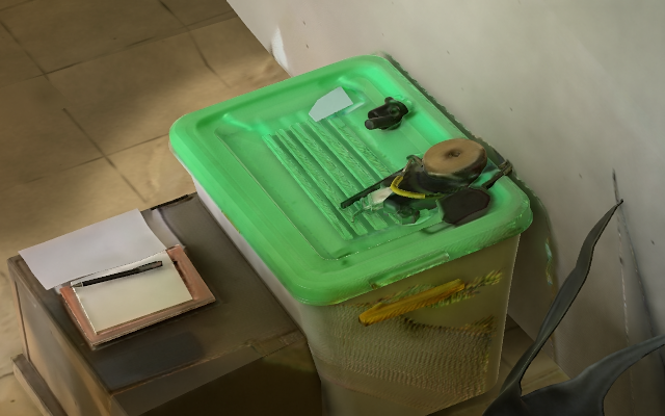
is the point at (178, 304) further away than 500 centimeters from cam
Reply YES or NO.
NO
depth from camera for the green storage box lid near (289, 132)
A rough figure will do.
386 centimeters
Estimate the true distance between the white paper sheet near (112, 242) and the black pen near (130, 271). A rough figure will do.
11 centimeters
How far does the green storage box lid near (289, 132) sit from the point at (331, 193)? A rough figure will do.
20 centimeters
